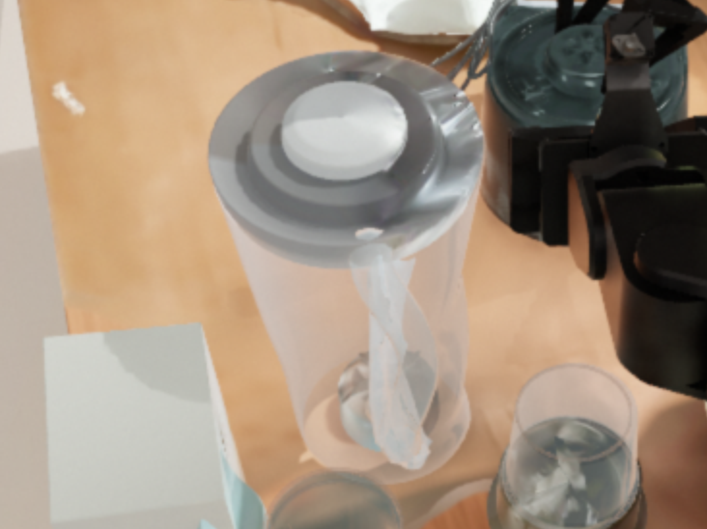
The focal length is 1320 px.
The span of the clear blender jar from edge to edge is 125 mm.
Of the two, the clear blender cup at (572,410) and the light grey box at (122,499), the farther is the clear blender cup.
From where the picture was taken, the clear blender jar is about 636 mm away.
